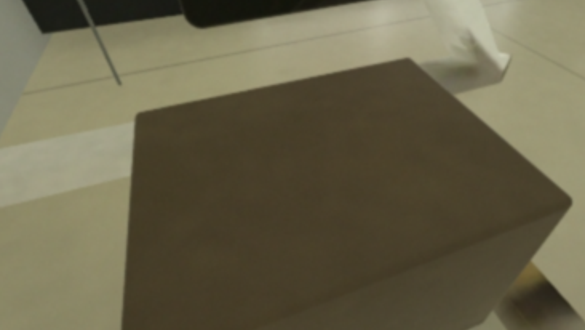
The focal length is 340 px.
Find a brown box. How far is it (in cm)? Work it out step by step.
Position in the image: (290, 215)
Endpoints: (127, 217), (562, 217)
Size in pixels = 562 − 127 = 435 px
Actual size ≈ 19.1 cm
Depth = focal length × actual size ÷ size in pixels = 340 × 19.1 ÷ 435 = 14.9 cm
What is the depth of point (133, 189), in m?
0.159
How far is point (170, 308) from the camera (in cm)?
11.9
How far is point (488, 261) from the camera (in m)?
0.161
